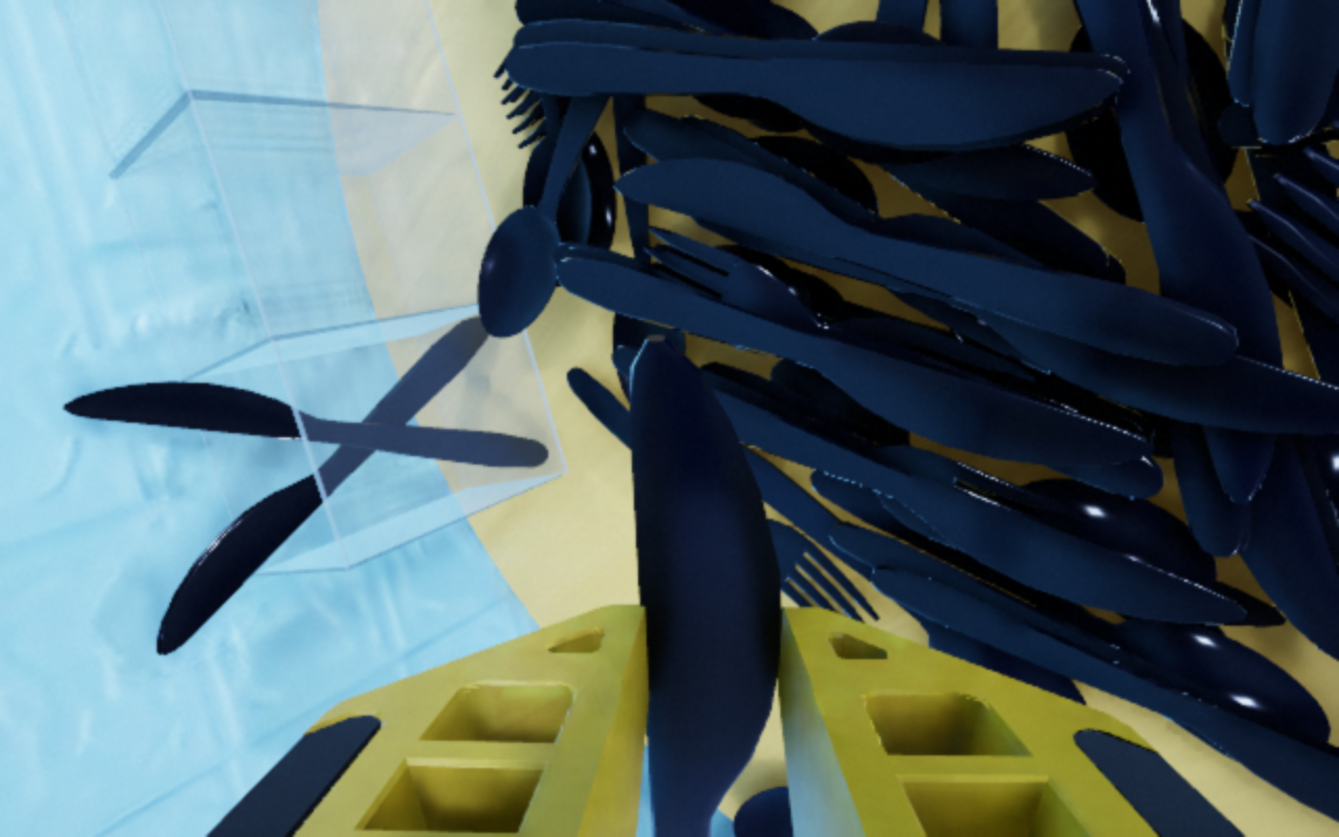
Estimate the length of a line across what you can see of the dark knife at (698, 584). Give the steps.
Actual size ≈ 1.6 cm
Edges: (638, 588), (780, 580)
Size in pixels = √((780 − 638)² + (588 − 580)²) = 142 px
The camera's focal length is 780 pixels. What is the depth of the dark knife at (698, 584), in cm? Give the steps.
Depth = focal length × actual size ÷ size in pixels = 780 × 1.6 ÷ 142 = 8.8 cm
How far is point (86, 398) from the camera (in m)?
0.261
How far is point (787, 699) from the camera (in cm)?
8.9
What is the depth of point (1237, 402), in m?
0.155
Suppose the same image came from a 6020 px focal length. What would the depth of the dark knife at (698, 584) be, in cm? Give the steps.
Depth = focal length × actual size ÷ size in pixels = 6020 × 1.6 ÷ 142 = 67.8 cm
